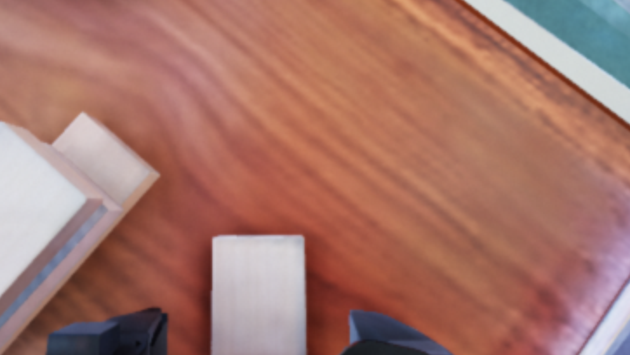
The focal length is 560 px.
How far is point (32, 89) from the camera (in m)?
0.198
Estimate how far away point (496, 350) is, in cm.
18.7
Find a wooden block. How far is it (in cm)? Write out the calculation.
Pixel: (249, 263)
Edges: (212, 303), (306, 303)
Span in pixels = 306 - 212 = 94 px
True span ≈ 3.0 cm
Distance = focal length * true span / span in pixels = 560 * 3.0 / 94 = 17.9 cm
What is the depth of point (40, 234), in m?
0.133
